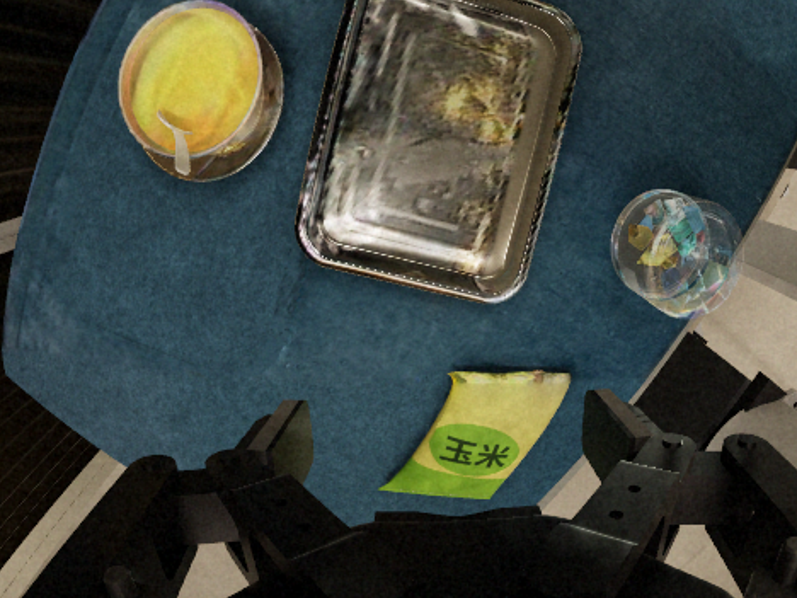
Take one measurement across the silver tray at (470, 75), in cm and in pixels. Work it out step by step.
Real size ~ 19.2 cm
Edge pixels: (320, 100), (556, 160)
Apparent size = sqrt((556 - 320)**2 + (160 - 100)**2) = 244 px
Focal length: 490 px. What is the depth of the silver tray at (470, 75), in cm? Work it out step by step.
Distance from the camera = focal length * real size / apparent size = 490 * 19.2 / 244 = 38.6 cm
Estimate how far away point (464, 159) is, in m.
0.389
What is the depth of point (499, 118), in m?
0.381
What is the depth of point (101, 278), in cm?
40.9
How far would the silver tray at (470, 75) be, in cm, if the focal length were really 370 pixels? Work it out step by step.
Distance from the camera = focal length * real size / apparent size = 370 * 19.2 / 244 = 29.1 cm
